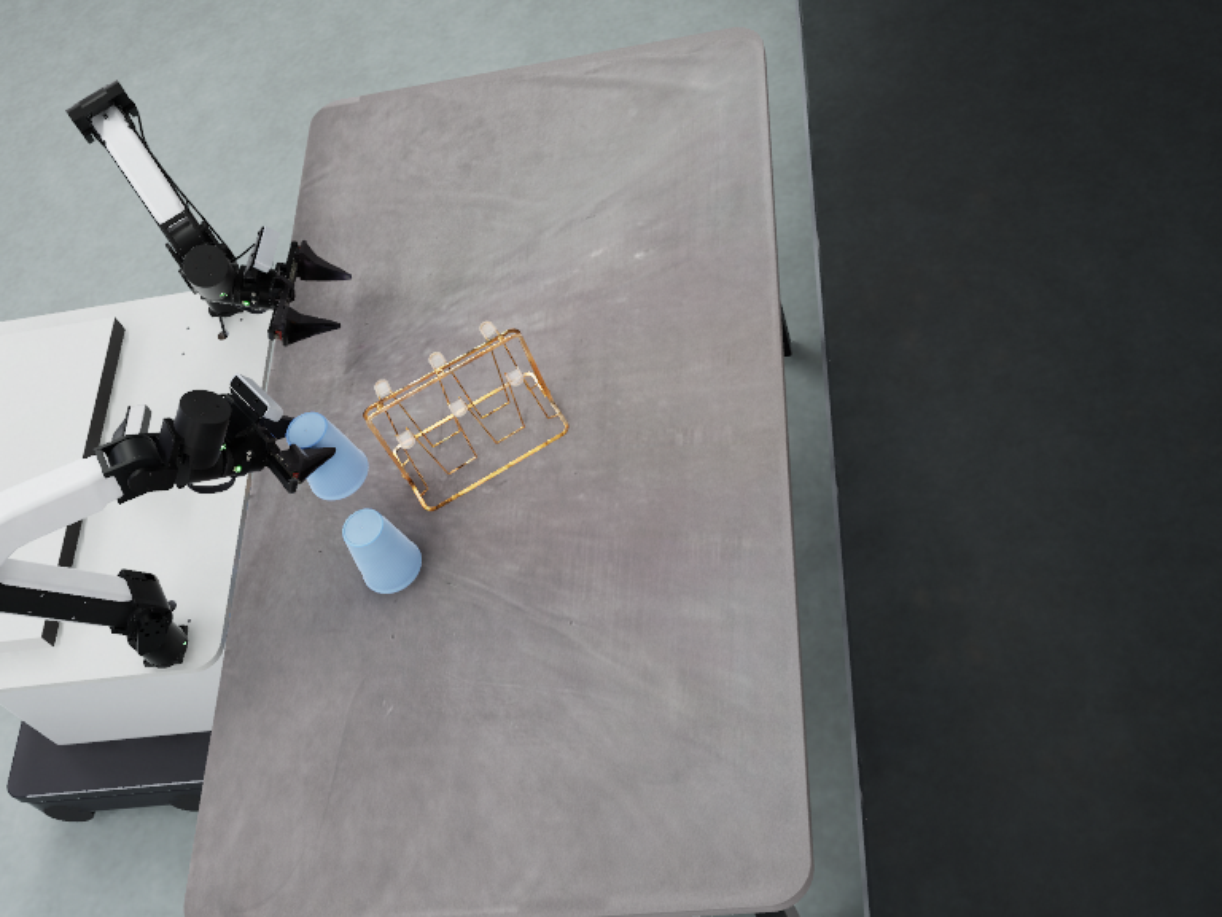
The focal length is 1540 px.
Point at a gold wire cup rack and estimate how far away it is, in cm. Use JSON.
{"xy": [408, 441], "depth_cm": 200.3}
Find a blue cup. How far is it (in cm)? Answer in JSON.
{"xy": [331, 483], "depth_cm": 200.1}
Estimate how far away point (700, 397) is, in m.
2.103
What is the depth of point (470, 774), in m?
1.888
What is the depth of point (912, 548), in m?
2.742
